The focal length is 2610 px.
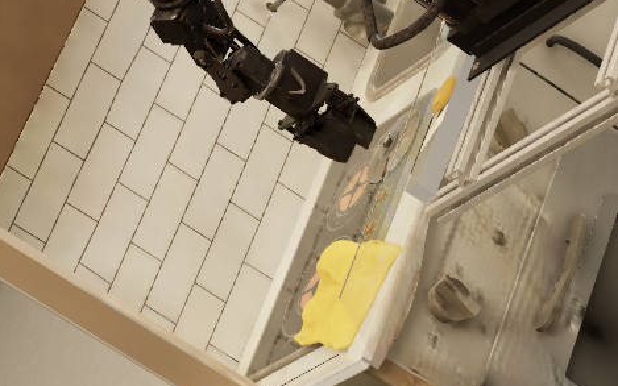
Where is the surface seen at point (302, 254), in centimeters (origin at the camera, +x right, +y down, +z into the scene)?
(-0.6, 5.9, 250.4)

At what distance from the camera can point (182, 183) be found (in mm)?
2536

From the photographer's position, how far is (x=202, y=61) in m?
2.365

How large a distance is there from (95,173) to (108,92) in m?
0.088

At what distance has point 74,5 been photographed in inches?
94.55

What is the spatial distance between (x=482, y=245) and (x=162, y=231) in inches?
13.20

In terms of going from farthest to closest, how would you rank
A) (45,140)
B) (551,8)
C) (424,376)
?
1. (45,140)
2. (424,376)
3. (551,8)

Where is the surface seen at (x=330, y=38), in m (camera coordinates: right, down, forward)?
(0.022, -0.159, 2.688)

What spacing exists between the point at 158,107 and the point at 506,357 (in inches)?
18.08

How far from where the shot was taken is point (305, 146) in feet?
8.615

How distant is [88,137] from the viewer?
98.40 inches

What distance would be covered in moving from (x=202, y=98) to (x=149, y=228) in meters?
0.159

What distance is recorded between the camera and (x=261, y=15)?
265.3 cm

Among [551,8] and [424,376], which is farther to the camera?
[424,376]

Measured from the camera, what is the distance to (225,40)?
2.368 metres

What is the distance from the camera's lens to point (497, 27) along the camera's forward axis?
2.170 meters
